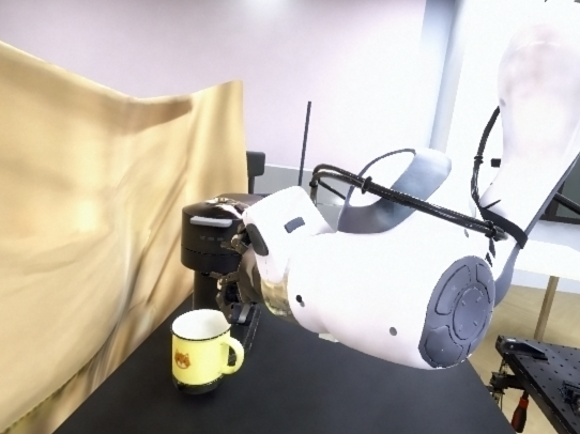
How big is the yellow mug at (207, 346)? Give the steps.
True size: about 11.9 cm
Edges: (205, 309), (209, 382)
Apparent size = sqrt((209 - 205)^2 + (382 - 309)^2) = 73 px
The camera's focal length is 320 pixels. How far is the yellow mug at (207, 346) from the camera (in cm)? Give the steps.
Distance = focal length * true size / apparent size = 320 * 11.9 / 73 = 52.2 cm
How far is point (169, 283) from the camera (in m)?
1.112
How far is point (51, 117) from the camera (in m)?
0.495
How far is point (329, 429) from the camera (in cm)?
50.5
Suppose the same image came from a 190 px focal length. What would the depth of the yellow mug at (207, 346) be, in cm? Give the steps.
Distance = focal length * true size / apparent size = 190 * 11.9 / 73 = 31.0 cm
